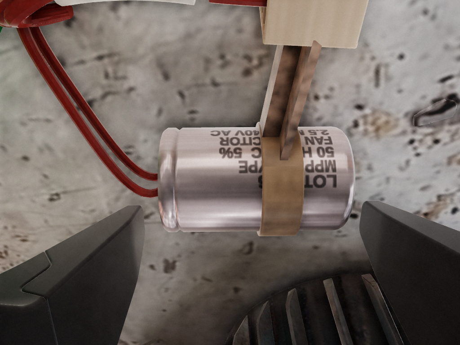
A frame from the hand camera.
The end effector reaches point <359, 136> with its fingertips after moving 0.03m to the right, 0.02m up and 0.01m forward.
In this image, the depth of point <255, 32> is roughly 0.10m.
Aligning the fingers with point <250, 291>, as seen in the wrist camera, takes a vertical move of 0.05m down.
Point <250, 291> is at a depth of 0.16m.
Aligning the fingers with point <255, 32>, as seen in the wrist camera, takes a vertical move of 0.05m up.
